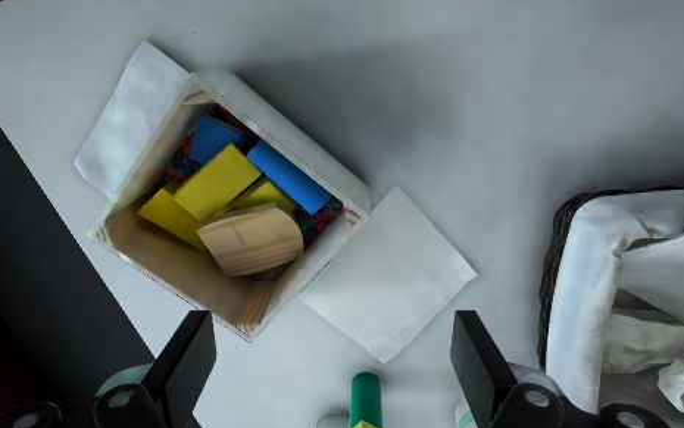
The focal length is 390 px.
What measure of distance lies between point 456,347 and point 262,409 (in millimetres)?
321

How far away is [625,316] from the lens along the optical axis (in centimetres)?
29.0

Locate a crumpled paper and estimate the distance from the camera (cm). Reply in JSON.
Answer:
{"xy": [636, 349], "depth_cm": 29.1}

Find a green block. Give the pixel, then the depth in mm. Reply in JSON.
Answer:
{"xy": [361, 408], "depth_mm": 325}

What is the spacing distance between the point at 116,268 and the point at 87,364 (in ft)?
1.769

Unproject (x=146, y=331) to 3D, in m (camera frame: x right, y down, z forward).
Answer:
(-0.183, 0.111, 0.362)

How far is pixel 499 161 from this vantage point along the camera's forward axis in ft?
0.940

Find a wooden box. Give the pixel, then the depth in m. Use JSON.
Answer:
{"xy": [244, 297], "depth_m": 0.307}

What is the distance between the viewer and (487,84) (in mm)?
269

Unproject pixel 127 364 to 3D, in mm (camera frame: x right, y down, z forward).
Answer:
(-404, 283, 726)

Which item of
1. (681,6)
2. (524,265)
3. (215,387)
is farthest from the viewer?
(215,387)

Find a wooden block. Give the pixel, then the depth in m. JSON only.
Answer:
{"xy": [247, 233], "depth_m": 0.284}

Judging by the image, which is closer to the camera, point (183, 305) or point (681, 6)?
point (681, 6)

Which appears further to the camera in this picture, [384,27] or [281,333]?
[281,333]

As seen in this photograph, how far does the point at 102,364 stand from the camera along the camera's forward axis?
28.68 inches

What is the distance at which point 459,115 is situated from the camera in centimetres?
27.7

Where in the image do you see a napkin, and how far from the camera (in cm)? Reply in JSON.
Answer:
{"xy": [394, 300], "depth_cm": 33.2}

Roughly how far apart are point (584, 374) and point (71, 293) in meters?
0.758

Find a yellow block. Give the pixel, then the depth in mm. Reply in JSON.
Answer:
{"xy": [208, 194], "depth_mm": 274}

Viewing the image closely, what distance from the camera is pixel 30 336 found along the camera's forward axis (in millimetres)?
712

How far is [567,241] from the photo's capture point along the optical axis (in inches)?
9.90

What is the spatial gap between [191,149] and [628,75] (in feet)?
0.986

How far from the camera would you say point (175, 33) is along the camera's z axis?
269mm
